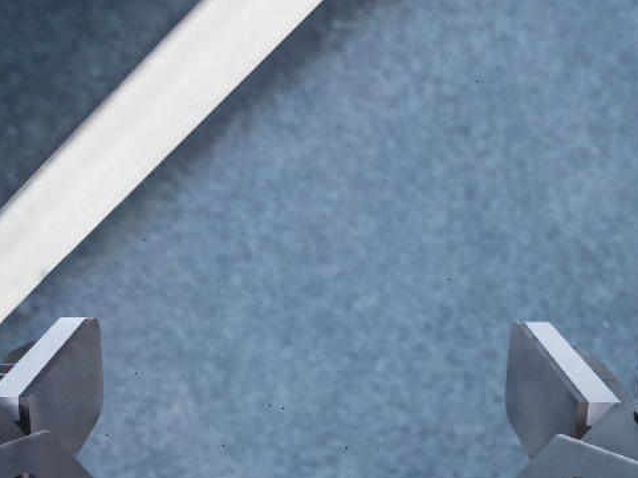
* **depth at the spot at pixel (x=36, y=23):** 0.32 m
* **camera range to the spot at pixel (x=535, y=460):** 0.08 m
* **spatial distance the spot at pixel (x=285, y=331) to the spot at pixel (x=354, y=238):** 0.06 m
